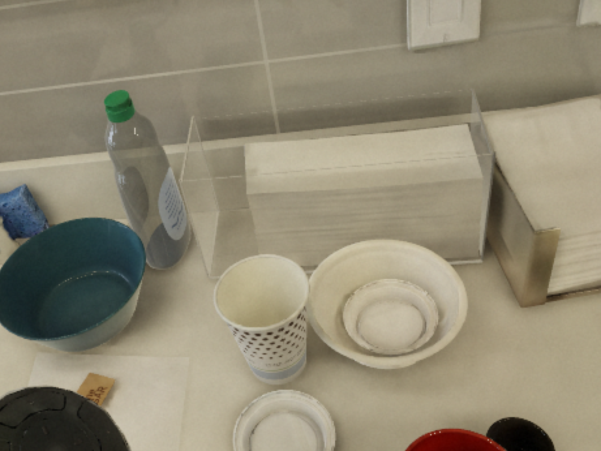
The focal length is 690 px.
How long is the patterned paper cup at (267,304)? Say it as you would aloud.
Answer: Thirteen centimetres.
Ranking the dish soap bottle at (147,207) and the shallow round white dish at (270,442) by distance from the camera, which comes out farther?
Answer: The dish soap bottle.
For a two-finger grasp, how wide is the patterned paper cup at (267,304)? Say it as you would aloud.
Answer: Eight centimetres.
Find which of the napkin holder at (522,248) and the blue bowl at (69,299) lies farther from the camera.
Answer: The blue bowl.
